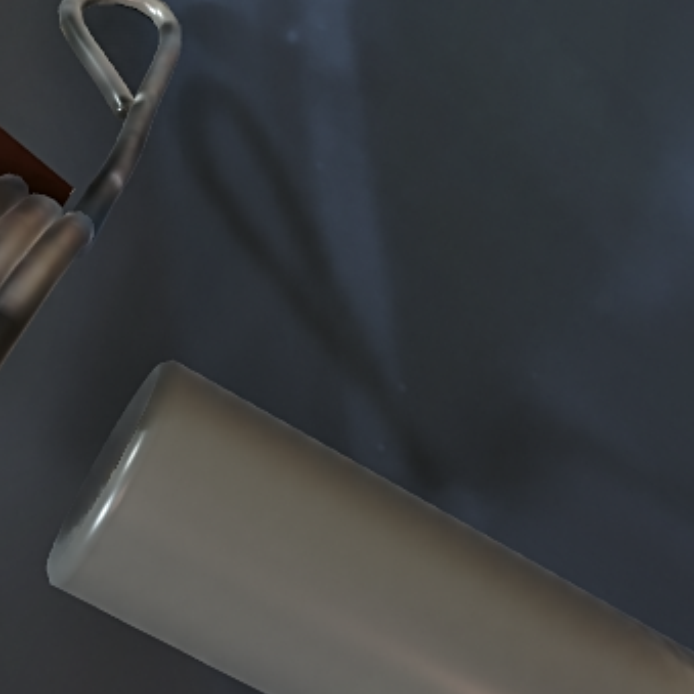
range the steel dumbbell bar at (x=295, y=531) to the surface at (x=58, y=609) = 8.6 cm
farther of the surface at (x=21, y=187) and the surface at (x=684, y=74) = the surface at (x=684, y=74)
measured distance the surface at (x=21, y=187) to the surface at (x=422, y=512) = 5.6 cm
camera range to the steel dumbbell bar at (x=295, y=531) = 9.3 cm
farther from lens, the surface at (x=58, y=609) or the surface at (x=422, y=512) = the surface at (x=58, y=609)
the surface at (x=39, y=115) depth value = 16.1 cm
